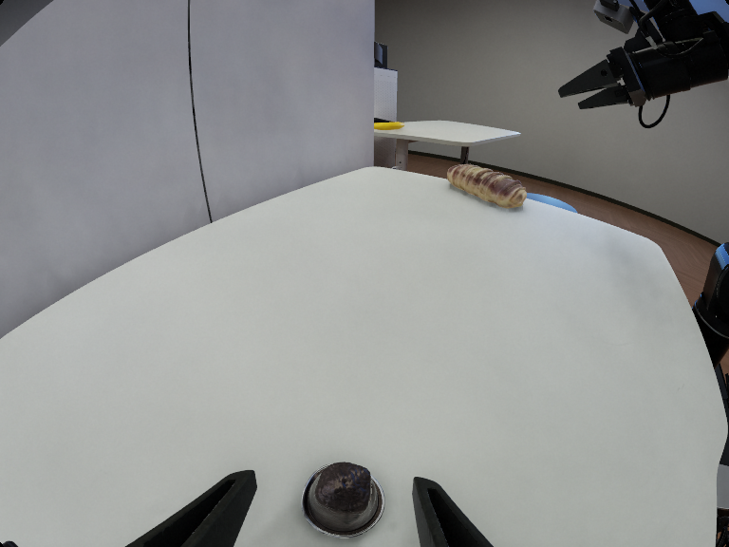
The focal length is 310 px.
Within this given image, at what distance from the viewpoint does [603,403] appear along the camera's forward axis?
14.7cm

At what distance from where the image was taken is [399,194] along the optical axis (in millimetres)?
478

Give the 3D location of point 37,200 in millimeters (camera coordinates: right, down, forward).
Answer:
(-332, -74, 184)

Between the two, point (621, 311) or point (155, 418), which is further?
point (621, 311)

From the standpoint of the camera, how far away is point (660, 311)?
216mm

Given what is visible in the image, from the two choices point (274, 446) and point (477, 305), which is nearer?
point (274, 446)

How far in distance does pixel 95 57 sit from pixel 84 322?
10.65 inches

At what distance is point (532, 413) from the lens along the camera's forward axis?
150mm

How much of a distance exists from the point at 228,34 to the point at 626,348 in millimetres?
546

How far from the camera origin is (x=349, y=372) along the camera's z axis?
0.18m

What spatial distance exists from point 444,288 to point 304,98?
0.38 metres

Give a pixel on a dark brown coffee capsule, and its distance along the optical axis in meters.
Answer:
(333, 487), 0.094 meters

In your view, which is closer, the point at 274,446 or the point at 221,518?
the point at 221,518

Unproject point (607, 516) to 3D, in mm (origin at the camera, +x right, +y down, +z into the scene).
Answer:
(121, 120, 86)

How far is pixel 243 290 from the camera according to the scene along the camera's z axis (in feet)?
0.84

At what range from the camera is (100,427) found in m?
0.13

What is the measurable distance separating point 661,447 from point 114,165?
531 mm

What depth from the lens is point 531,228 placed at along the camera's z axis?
37.6cm
